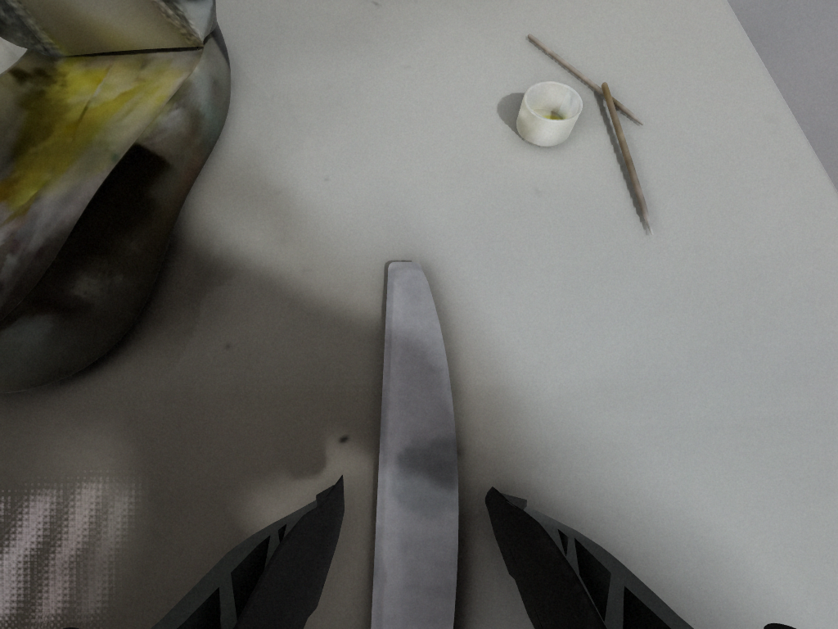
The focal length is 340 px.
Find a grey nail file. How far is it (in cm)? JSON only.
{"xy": [405, 522], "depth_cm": 12.1}
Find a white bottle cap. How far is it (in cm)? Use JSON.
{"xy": [559, 108], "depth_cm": 19.8}
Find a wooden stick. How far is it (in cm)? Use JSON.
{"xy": [605, 92], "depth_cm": 20.2}
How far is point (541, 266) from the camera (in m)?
0.165
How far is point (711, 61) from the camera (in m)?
0.222
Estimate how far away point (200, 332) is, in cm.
15.1
